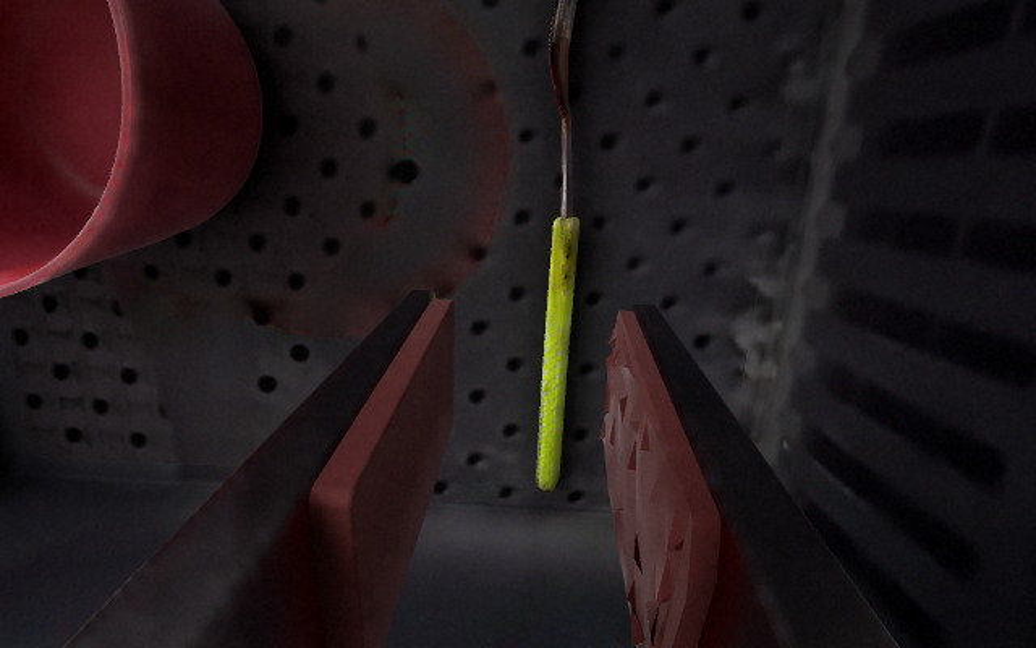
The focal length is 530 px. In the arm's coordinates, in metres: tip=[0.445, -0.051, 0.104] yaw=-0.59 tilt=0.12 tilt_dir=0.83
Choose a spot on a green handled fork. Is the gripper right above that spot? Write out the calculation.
Green handled fork: pixel (549, 472)
Where the gripper would land: (532, 265)
Gap right in the picture ~ 0.010 m
Gap up in the picture ~ -0.070 m
Picture right, in the arm's axes = (cos(yaw), sin(yaw)) = (cos(-0.59), sin(-0.59)) = (0.831, -0.556)
Picture up, in the arm's axes = (-sin(yaw), cos(yaw)) = (0.556, 0.831)
Move = gap right * picture right + gap up * picture up = 0.010 * (0.831, -0.556) + (-0.070) * (0.556, 0.831) = (-0.031, -0.064) m
Goal = tip + move = (0.445, -0.051) + (-0.031, -0.064) = (0.414, -0.115) m
Length of the move = sqrt((-0.031)**2 + (-0.064)**2) = 0.071 m
Lined up (within 0.02 m)? 0.071 >= 0.02, so no
